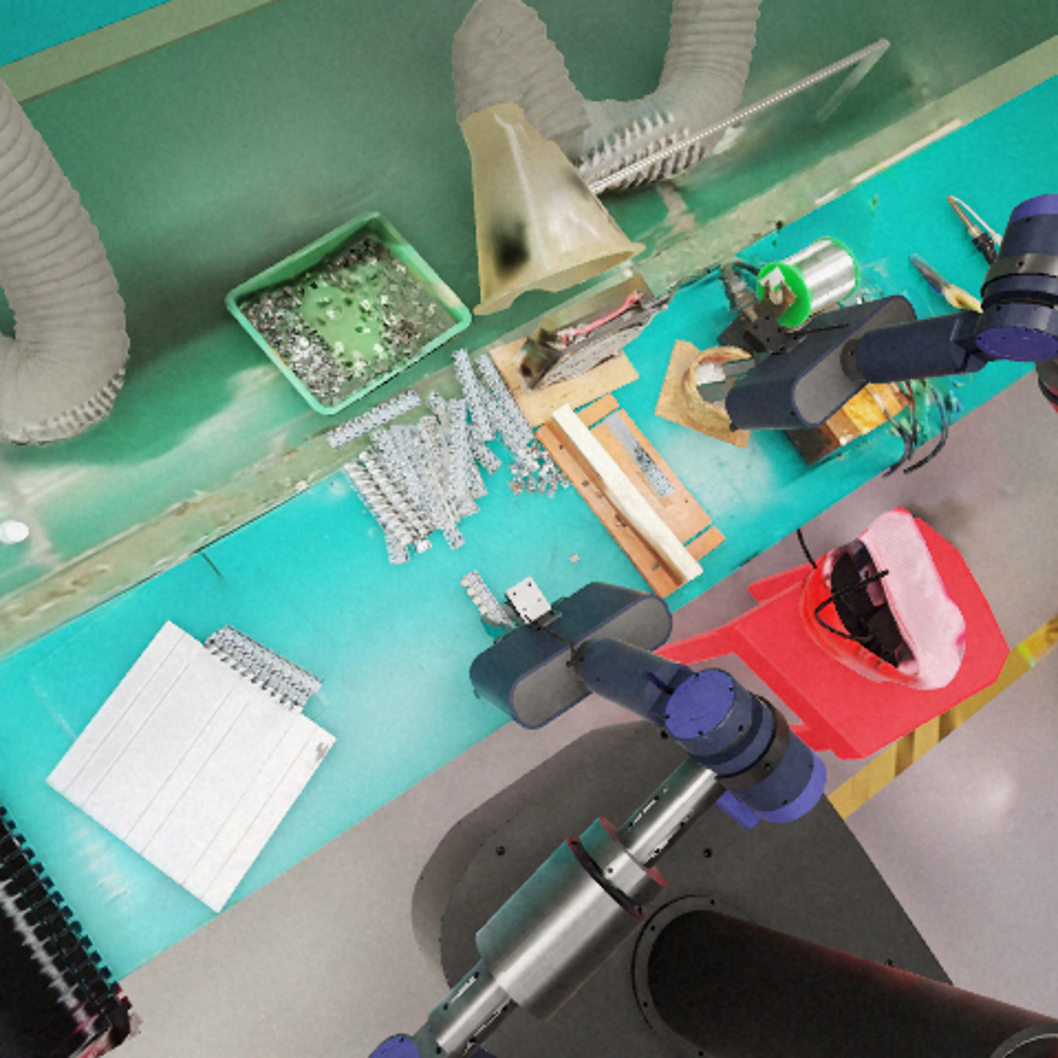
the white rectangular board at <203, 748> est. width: 19.5 centimeters
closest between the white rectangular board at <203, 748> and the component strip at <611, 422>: the white rectangular board
